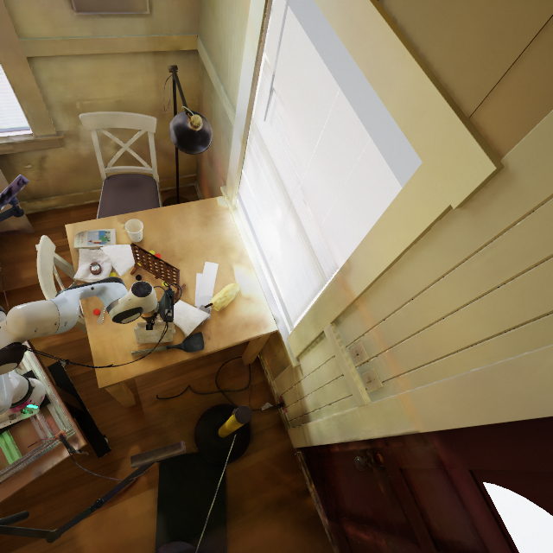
how far away is the spot at pixel (320, 547) from the camera in this shot
2.20 m
Is it the folded cloth at (88, 255) or the chair at (116, 200) that's closer to the camera?
the folded cloth
How far does the brown game rack at (152, 257) lie from the point of view of this shot?
1.73 m
